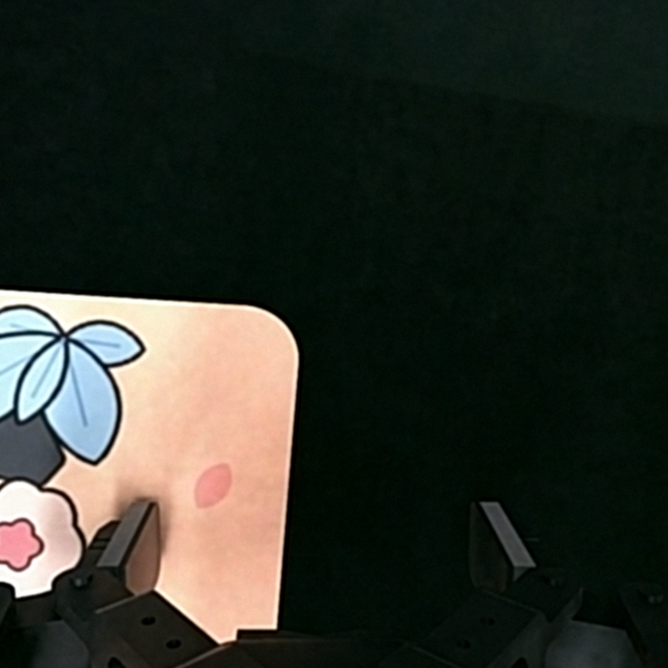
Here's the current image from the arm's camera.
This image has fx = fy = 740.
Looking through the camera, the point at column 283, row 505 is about 212 mm away.
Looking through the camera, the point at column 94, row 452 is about 201 mm away.
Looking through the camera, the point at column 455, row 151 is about 202 mm away.
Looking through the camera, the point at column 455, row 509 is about 223 mm away.
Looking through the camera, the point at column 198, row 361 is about 201 mm away.
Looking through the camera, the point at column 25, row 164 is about 186 mm away.
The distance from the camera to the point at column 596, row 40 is 202 mm.
